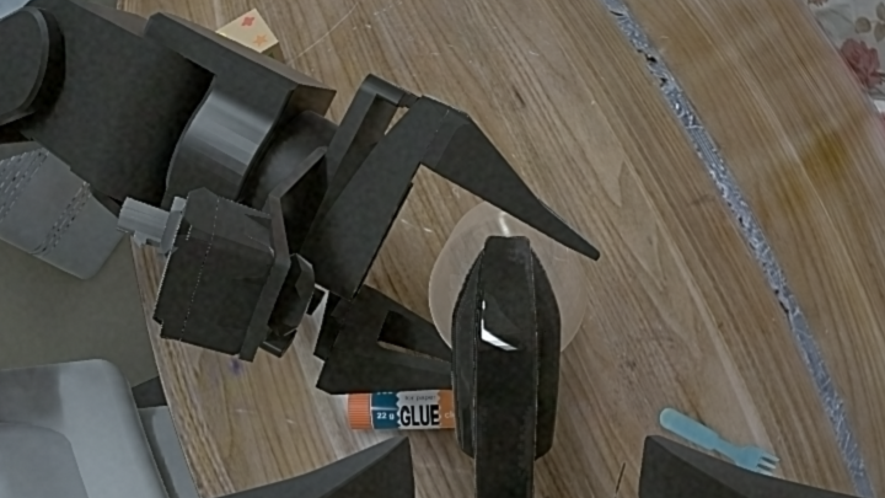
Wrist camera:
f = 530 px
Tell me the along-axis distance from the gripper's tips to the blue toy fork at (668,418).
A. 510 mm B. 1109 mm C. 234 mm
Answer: C
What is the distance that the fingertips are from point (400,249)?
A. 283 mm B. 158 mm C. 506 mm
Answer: A
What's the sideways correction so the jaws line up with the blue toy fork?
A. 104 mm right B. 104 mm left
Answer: A
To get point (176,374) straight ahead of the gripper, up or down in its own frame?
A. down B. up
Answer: A
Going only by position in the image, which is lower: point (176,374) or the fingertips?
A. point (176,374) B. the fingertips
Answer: B
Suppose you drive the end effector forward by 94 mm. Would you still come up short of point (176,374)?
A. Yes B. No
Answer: A
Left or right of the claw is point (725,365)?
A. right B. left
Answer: A
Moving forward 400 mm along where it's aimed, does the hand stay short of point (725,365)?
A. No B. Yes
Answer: A
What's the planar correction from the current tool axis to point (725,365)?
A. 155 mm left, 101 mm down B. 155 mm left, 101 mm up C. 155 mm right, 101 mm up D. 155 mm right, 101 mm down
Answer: D
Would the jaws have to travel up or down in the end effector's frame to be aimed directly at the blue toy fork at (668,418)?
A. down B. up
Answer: A
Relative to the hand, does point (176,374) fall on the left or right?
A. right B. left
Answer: B
